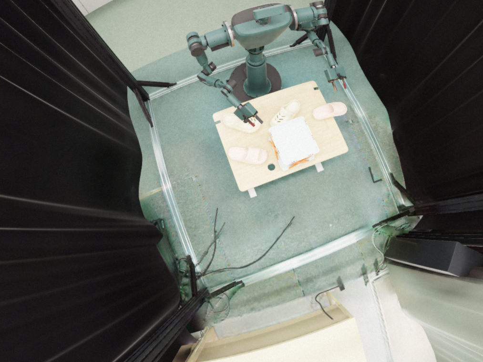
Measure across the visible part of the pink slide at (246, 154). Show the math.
Real size ~ 26.1 cm
Edge pixels: (227, 153), (266, 157)
Size in pixels = sqrt((266 - 227)**2 + (157 - 153)**2) = 39 px
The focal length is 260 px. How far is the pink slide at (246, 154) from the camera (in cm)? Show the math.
Distance = focal length * real size / size in pixels = 260 * 26.1 / 39 = 174.0 cm
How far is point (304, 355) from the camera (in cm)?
142.1
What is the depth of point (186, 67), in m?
2.499
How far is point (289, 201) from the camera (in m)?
2.302
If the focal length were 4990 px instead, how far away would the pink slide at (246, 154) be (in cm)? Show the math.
Distance = focal length * real size / size in pixels = 4990 * 26.1 / 39 = 3339.5 cm
